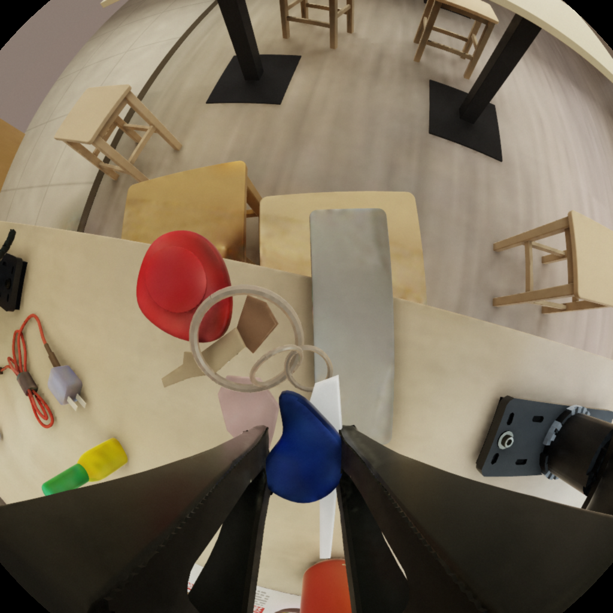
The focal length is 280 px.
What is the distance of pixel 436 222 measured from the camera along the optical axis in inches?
36.61

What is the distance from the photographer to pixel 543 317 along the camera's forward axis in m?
0.882

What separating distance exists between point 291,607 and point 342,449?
338 millimetres

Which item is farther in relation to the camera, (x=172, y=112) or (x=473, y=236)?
(x=172, y=112)

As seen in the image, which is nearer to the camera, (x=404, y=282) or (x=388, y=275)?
(x=388, y=275)

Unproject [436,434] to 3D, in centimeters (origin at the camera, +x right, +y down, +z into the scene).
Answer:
(10.4, 10.2, 18.6)

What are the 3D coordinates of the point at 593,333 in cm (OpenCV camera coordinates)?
(147.0, 13.6, 85.3)

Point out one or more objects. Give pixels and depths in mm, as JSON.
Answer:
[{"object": "keychain", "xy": [303, 469], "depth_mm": 63}, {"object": "grey charger", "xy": [60, 375], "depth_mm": 186}, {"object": "stool", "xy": [83, 121], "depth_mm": 576}]

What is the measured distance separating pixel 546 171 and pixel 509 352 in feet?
4.819

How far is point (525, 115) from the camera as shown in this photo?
3.020ft

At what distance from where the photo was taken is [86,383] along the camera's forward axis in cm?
20.6

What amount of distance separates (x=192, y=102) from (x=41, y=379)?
1.392 m

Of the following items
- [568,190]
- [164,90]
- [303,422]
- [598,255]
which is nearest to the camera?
[303,422]

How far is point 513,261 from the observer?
90.3 centimetres

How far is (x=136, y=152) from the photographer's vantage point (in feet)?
2.623

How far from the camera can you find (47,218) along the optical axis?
3.463ft

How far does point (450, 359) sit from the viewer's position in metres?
0.189

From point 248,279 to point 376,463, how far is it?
175 millimetres
